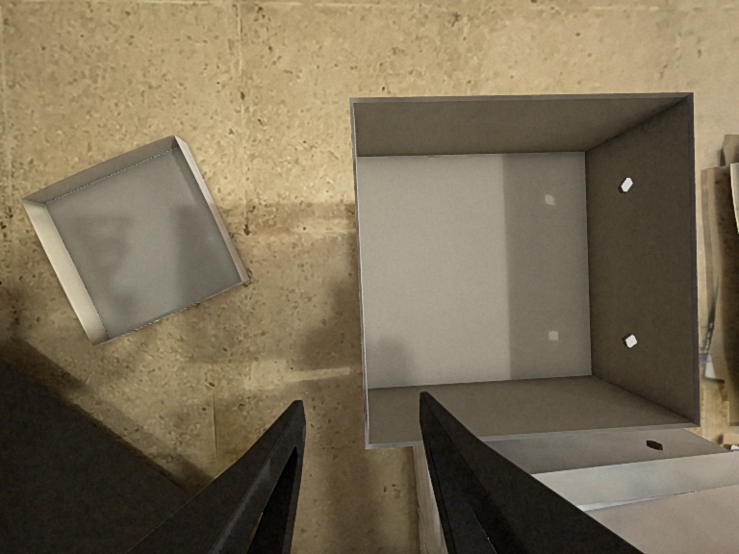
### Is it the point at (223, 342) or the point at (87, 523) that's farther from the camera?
point at (223, 342)

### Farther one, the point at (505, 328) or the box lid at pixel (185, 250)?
box lid at pixel (185, 250)

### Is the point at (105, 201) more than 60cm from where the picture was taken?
No

